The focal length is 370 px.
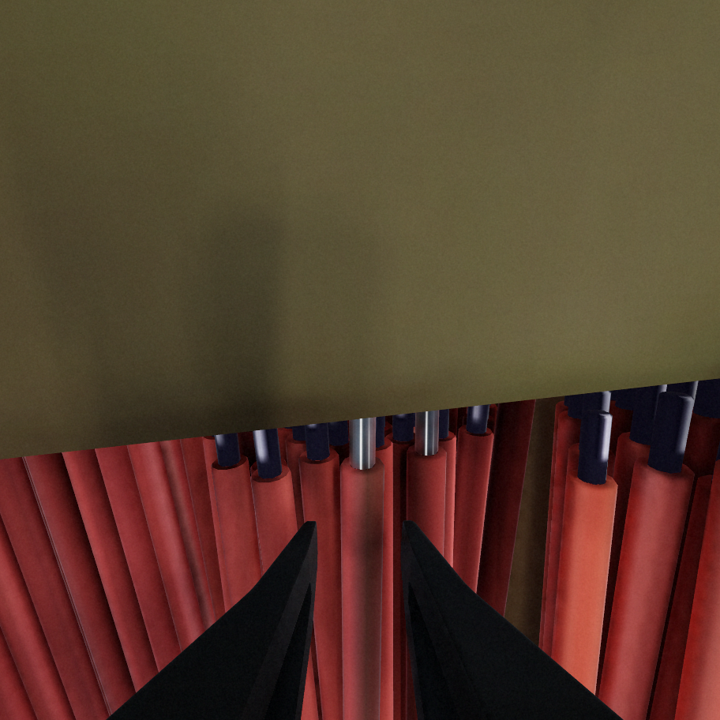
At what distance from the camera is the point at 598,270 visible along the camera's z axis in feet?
0.185

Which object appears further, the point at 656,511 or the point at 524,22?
the point at 656,511

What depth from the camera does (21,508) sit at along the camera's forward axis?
17.5cm

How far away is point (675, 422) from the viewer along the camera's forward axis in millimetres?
94

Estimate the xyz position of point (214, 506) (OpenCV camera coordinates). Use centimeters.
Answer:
(-5.8, 5.9, 14.8)

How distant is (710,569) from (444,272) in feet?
0.327

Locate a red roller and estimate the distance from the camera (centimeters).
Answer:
(361, 576), 11.1 centimeters

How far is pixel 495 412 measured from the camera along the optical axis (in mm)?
165

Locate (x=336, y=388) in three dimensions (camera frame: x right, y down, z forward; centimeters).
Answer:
(-0.4, 0.5, 6.2)

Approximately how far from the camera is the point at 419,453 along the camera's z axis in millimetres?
120

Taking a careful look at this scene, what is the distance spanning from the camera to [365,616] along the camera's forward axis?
0.376 ft

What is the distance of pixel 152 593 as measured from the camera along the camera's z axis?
187mm

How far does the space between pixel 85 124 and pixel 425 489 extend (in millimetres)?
116

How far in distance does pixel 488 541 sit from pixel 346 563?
0.071 m

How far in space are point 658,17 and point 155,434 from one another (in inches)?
3.71

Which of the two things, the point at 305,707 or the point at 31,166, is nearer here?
the point at 31,166

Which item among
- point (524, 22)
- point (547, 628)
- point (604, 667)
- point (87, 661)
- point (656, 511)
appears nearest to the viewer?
point (524, 22)

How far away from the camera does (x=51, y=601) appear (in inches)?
7.31
